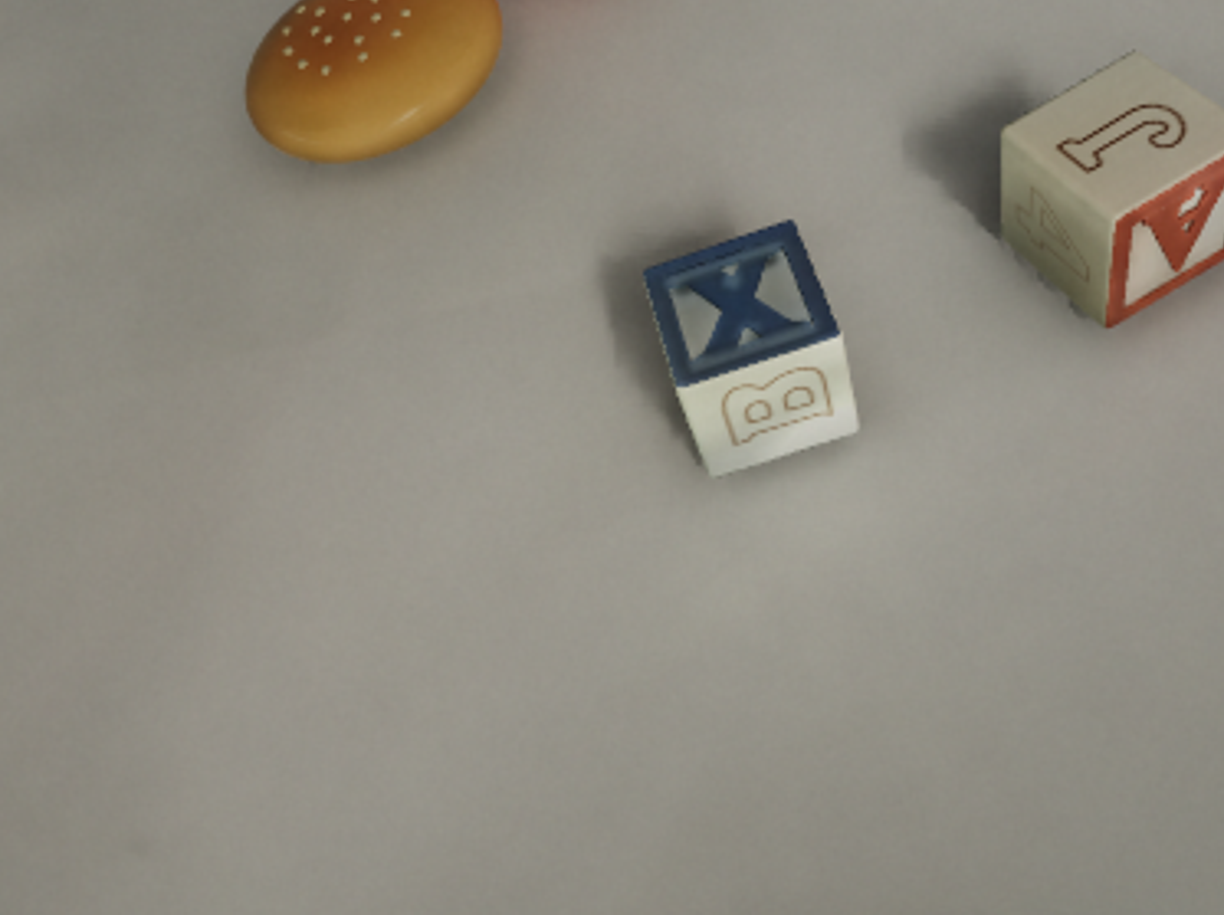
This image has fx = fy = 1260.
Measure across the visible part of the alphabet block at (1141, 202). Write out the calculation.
True size ~ 4.2 cm
Edge pixels: (1071, 85), (1189, 281)
Size in pixels = sqrt((1189 - 1071)**2 + (281 - 85)**2) = 229 px
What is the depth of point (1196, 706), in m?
0.191
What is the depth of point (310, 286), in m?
0.301
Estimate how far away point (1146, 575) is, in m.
0.205
